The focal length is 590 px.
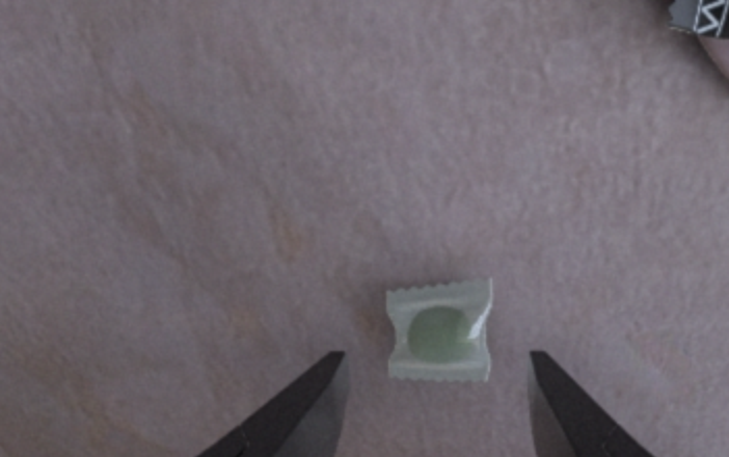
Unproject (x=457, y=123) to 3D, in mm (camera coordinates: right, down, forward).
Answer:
(22, -24, 129)

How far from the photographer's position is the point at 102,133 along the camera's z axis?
0.486ft

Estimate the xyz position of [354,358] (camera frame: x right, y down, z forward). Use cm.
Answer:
(0.0, 3.6, 17.2)

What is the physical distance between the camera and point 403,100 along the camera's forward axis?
12.9 centimetres

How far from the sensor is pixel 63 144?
5.96 inches

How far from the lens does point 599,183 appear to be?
0.13 meters

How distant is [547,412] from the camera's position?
0.383 feet

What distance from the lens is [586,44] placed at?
0.377 ft

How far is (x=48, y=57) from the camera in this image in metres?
0.14

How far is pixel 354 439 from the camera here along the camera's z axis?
0.19 metres

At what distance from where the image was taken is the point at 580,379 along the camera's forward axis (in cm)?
16.2
